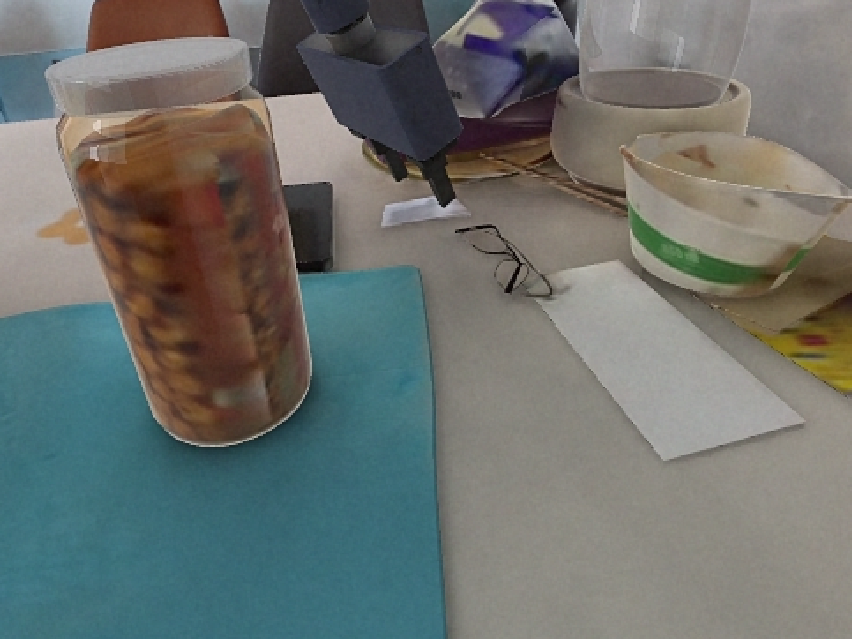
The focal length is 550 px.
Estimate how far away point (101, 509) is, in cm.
28.1
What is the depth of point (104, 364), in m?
0.38
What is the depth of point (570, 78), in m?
0.59
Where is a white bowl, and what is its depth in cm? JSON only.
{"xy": [678, 207], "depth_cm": 37.4}
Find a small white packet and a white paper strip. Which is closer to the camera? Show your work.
Small white packet: at (390, 212), depth: about 55.1 cm
White paper strip: at (669, 398), depth: about 31.8 cm
Compare the depths: 31.8 < 55.1
Closer to the camera: white paper strip
